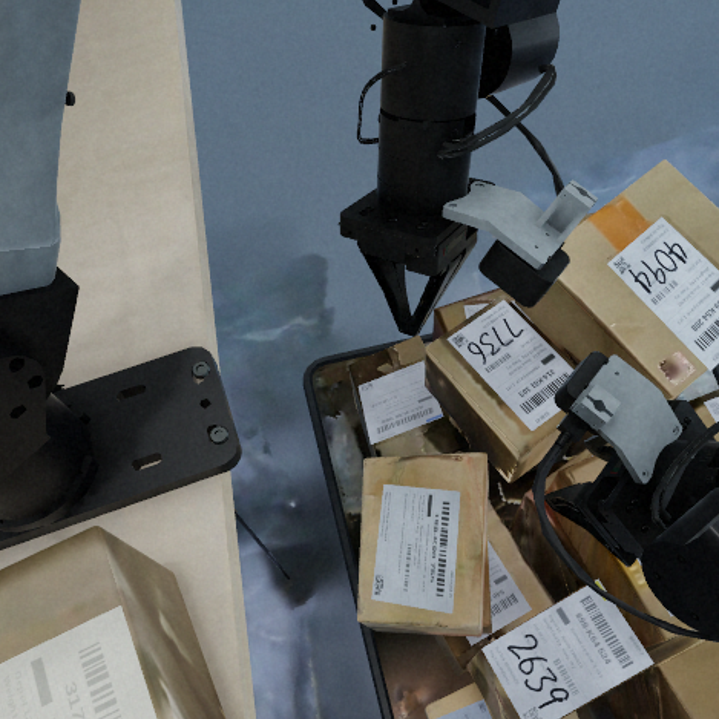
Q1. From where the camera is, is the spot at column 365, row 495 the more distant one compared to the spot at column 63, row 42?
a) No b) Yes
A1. b

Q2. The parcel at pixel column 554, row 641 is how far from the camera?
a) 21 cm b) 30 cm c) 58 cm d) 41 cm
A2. c

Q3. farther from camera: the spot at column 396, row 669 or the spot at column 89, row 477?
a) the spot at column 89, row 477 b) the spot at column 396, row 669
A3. b

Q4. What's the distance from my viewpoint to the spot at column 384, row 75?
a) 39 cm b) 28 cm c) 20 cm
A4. a

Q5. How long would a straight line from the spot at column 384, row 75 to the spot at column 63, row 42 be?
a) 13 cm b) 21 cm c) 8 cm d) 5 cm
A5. b

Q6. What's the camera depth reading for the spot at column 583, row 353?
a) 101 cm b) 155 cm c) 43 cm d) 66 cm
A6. d

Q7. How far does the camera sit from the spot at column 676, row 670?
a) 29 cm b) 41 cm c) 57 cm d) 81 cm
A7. c

